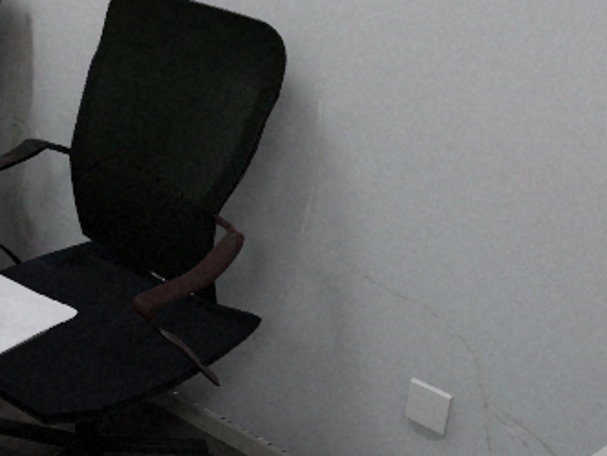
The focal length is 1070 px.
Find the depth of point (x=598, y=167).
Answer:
175 cm
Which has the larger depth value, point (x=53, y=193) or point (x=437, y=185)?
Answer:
Point (x=53, y=193)
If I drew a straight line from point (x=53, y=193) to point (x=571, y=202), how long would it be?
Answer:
128 cm
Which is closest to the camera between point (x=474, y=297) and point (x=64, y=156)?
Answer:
Point (x=474, y=297)
